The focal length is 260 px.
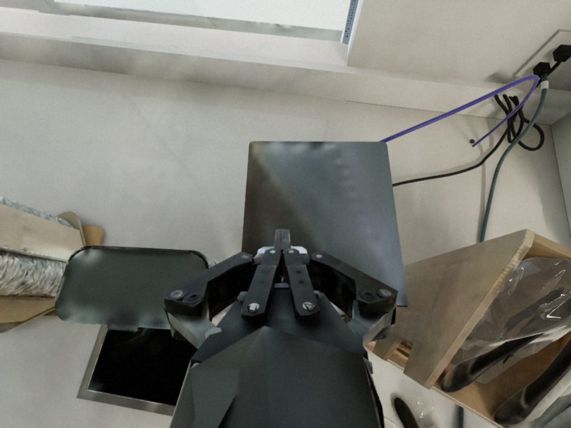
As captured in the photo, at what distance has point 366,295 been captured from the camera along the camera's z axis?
0.132 m

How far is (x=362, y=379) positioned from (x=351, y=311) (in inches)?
2.87

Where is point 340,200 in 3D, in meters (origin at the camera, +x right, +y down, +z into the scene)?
(0.074, -0.018, 0.346)

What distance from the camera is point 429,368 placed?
28.7cm

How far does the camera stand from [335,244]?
32.6cm

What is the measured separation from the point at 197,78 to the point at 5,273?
2.212 feet

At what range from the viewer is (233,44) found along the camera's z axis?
2.434ft

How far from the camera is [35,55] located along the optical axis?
0.829m

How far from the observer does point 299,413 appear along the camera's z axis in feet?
0.206

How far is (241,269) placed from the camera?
166 mm

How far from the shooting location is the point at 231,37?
29.59 inches

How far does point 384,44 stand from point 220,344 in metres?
0.755

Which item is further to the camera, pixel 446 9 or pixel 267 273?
pixel 446 9

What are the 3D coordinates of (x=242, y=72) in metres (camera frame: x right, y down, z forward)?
(-0.127, -0.416, 0.757)

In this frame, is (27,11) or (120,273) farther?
(27,11)

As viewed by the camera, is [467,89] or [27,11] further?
[27,11]

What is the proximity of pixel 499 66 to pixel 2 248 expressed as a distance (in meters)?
1.108
